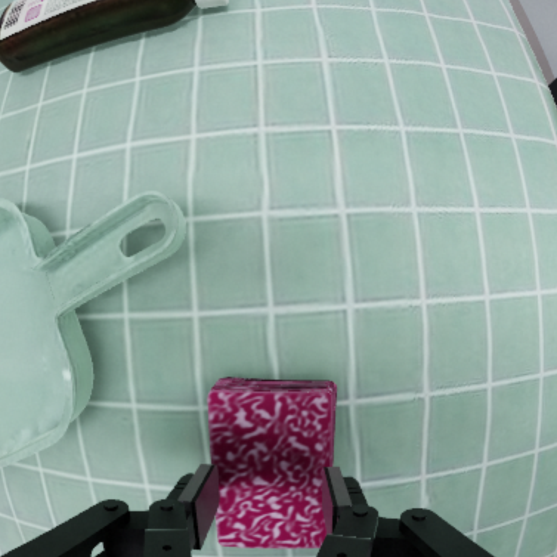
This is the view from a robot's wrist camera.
(1) is the camera less than 6.7 cm away from the dark brown bottle at (40, 25)
Solution: nope
(2) What distance is pixel (43, 52) from the camera at?
Solution: 17.9 cm from the camera.
(3) camera to pixel (6, 373) distance pls
Solution: About 17.7 cm.
(4) Which is the more distant of pixel (367, 511) and pixel (115, 16)?
Solution: That's pixel (115, 16).
(5) the depth at pixel (33, 253)?
Solution: Somewhere near 15.1 cm.
